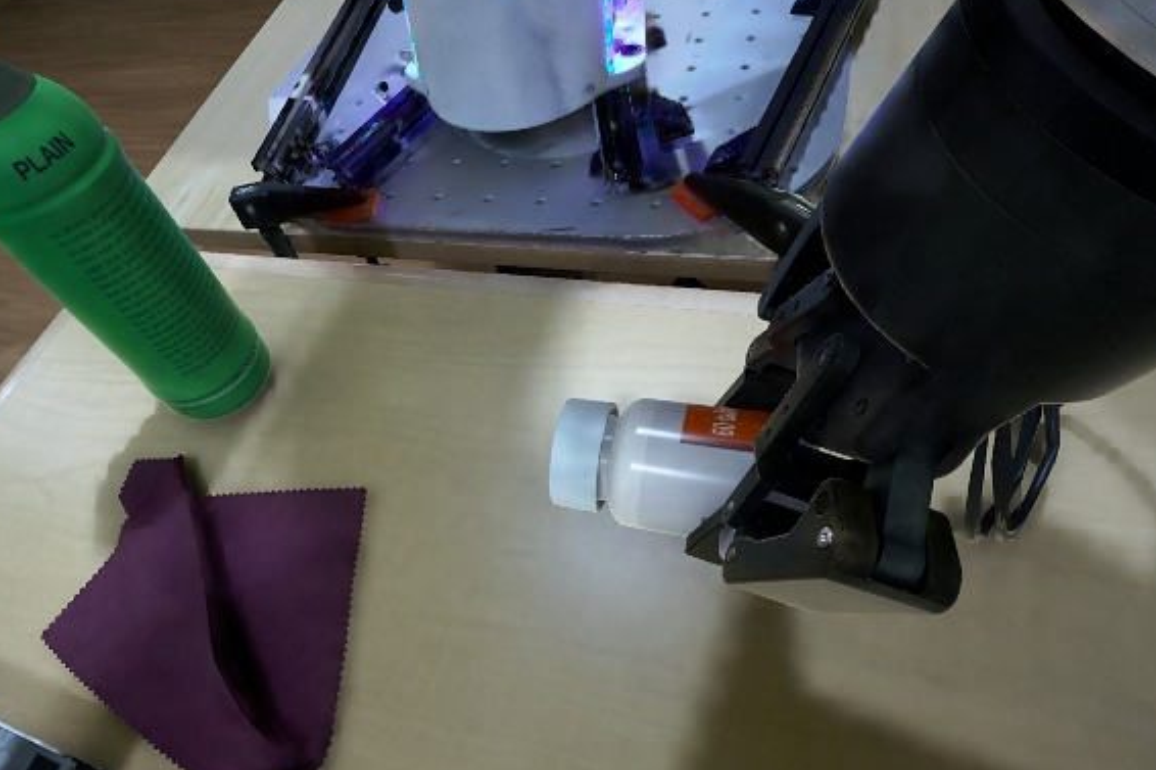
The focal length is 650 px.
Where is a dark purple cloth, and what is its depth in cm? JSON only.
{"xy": [199, 587], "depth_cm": 29.7}
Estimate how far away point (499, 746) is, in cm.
25.2
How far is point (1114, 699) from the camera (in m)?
0.22
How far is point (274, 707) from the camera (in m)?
0.28
